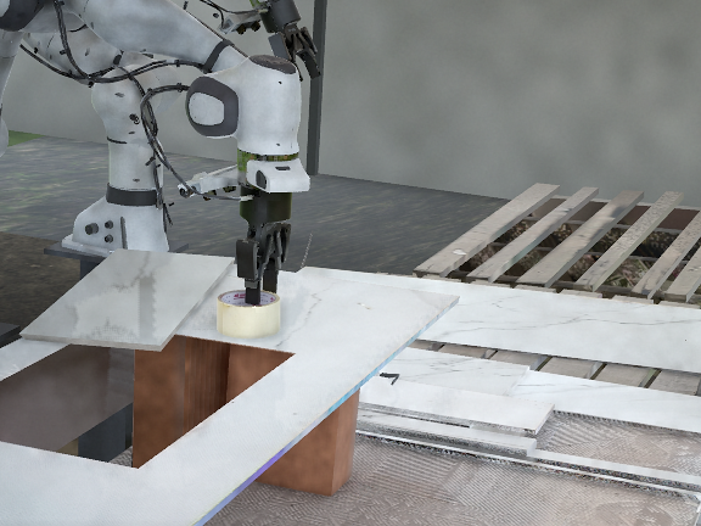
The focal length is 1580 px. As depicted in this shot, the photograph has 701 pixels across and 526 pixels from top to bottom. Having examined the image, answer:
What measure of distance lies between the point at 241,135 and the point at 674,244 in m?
2.064

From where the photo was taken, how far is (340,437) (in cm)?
243.2

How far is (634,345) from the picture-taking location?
10.651 ft

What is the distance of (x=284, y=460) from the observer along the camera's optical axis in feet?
8.065

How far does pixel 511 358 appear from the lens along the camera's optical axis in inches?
125.17

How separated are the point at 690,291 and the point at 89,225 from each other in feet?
4.501

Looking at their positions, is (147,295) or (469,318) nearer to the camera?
(147,295)

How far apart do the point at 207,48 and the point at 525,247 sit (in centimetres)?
178.0

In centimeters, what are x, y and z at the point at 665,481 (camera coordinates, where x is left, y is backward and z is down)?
(-50.8, -253.6, 35.3)

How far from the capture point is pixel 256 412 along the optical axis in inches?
77.83

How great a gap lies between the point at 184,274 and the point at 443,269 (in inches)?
53.70

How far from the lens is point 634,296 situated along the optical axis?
3611 millimetres

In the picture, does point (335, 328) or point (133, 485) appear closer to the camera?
point (133, 485)

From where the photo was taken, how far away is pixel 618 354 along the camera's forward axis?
3186 mm

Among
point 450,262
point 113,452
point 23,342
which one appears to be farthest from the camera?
point 450,262

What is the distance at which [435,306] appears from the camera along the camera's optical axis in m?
2.458

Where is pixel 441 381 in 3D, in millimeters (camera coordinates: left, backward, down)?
(-167, -2910, 219)
